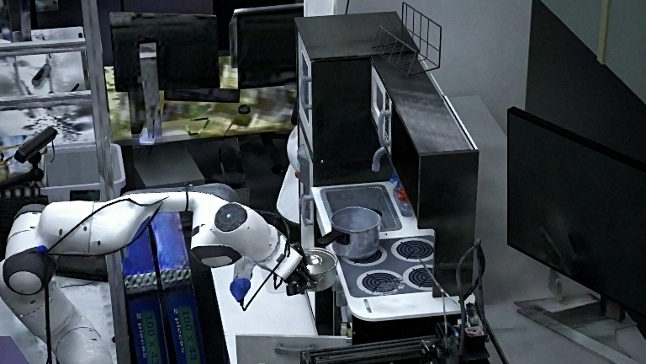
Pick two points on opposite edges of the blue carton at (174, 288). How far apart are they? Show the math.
Actual size ≈ 9.1 cm
Edges: (163, 291), (193, 285)
Size in the image = √((193 − 163)² + (291 − 285)²) = 31 px
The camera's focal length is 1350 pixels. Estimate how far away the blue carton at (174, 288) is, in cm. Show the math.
Distance = focal length × actual size ÷ size in the image = 1350 × 9.1 ÷ 31 = 396.3 cm
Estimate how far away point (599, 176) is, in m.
2.954
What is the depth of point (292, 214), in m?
4.105
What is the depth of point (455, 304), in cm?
312.1
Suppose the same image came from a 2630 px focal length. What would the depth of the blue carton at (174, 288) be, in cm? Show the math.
Distance = focal length × actual size ÷ size in the image = 2630 × 9.1 ÷ 31 = 772.0 cm
